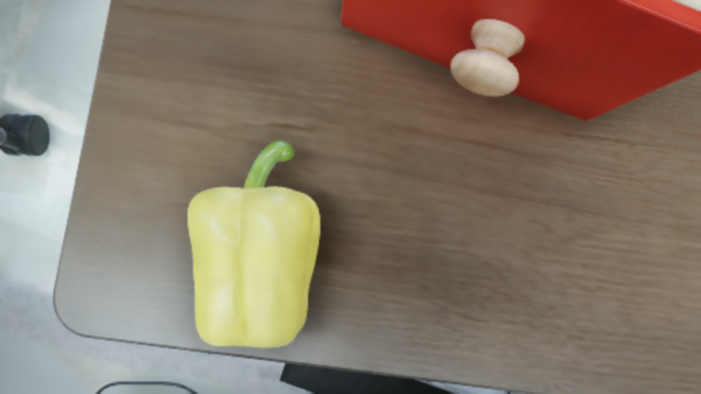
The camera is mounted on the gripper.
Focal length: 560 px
> How much further from the camera does the point at (x=307, y=45) appear to be than the yellow pepper seen at (x=229, y=235)? Tell me briefly.
That's about 52 millimetres.
> What is the distance between the camera and the point at (x=589, y=21)? Tell me briefly.
The point at (x=589, y=21) sits about 166 millimetres away.
> The point at (x=501, y=40) and the point at (x=195, y=119): which of them is farther from the lens? Tell me briefly.
The point at (x=195, y=119) is more distant.
> distance camera the point at (x=559, y=307)
Tell me briefly.
Its depth is about 230 millimetres.
